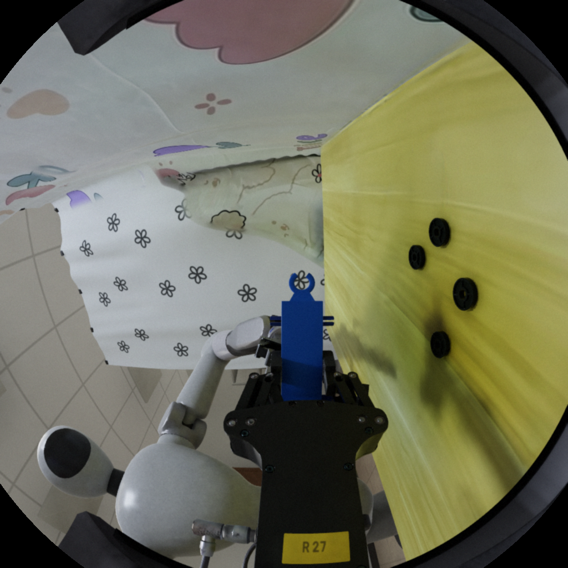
> In this image, how far are the gripper's fingertips from the wheel near <442, 339>?
13.4 centimetres.
